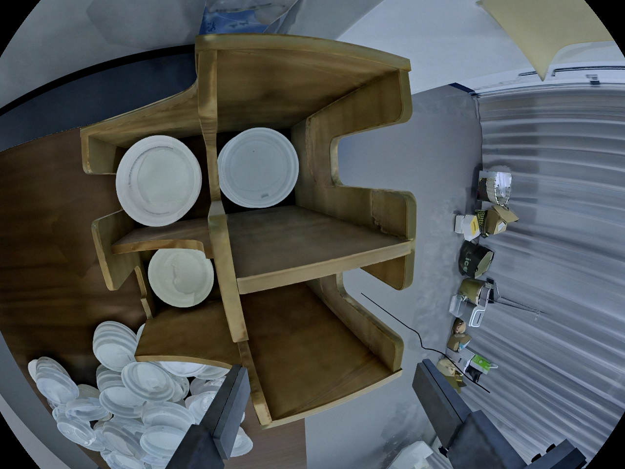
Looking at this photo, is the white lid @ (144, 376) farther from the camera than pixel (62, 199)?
Yes.

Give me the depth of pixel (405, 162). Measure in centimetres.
Approximately 167.7 cm.

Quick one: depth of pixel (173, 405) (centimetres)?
Approximately 26.2 cm.

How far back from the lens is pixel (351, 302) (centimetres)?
Approximately 22.2 cm.

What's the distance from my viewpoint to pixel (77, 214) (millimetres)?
Approximately 216 mm.

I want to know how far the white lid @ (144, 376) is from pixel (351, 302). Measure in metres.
Approximately 0.315 m.

